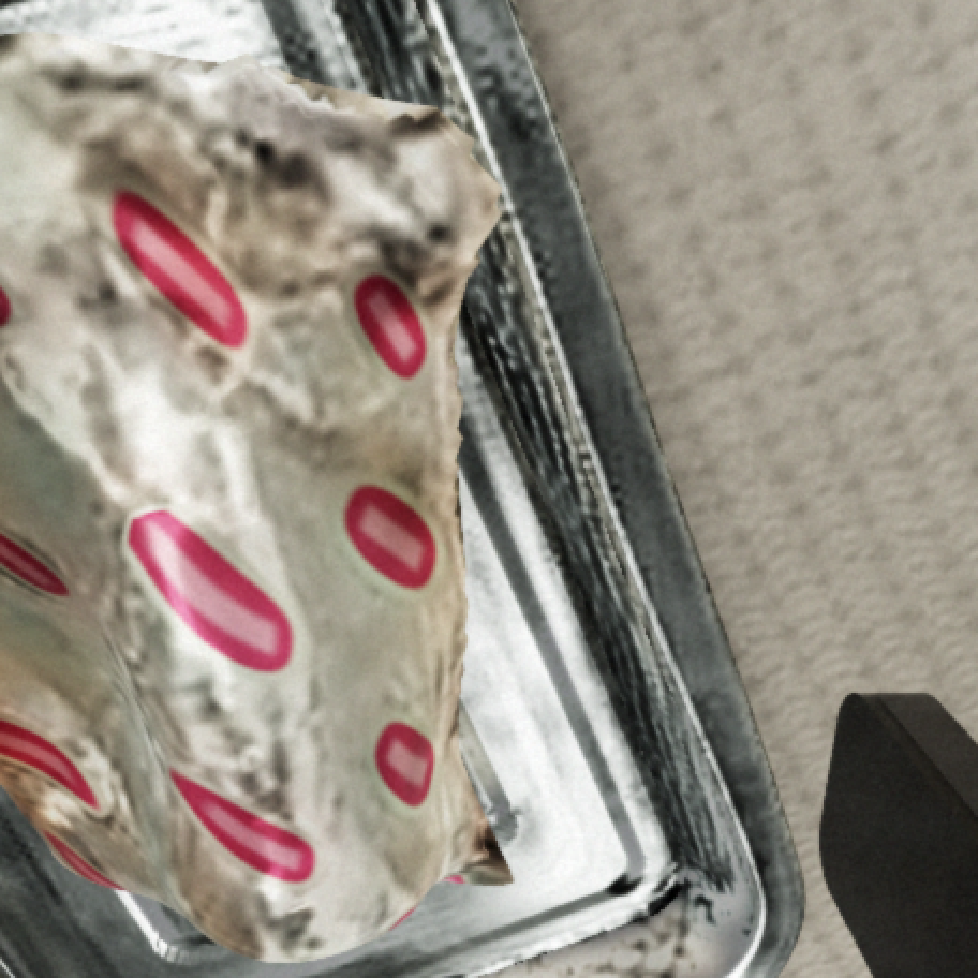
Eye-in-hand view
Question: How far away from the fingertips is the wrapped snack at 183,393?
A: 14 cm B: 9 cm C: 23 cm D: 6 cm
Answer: D

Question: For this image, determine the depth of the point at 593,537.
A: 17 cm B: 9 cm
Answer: A

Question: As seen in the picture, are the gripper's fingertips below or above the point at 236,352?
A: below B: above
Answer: A

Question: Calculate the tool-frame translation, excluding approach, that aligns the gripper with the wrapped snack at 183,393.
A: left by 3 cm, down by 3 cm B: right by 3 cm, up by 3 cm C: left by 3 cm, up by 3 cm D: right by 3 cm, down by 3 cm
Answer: C

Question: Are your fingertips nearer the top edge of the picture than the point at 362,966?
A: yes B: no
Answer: A

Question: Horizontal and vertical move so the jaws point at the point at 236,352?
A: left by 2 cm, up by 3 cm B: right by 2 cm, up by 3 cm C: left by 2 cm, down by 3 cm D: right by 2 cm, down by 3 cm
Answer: A

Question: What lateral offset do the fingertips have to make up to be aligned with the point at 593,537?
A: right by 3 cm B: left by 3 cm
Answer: A

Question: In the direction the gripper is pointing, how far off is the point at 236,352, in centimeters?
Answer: 4 cm.

